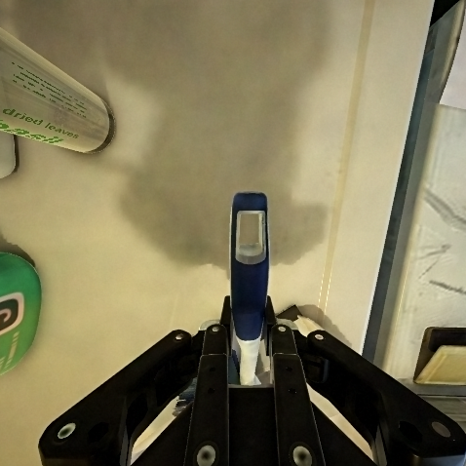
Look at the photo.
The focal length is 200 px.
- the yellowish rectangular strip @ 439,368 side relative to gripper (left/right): right
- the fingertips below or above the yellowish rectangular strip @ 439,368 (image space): above
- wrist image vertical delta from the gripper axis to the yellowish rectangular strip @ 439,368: down: 0.15 m
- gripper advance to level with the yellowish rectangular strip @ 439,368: 0.10 m
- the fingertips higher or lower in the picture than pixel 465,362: higher
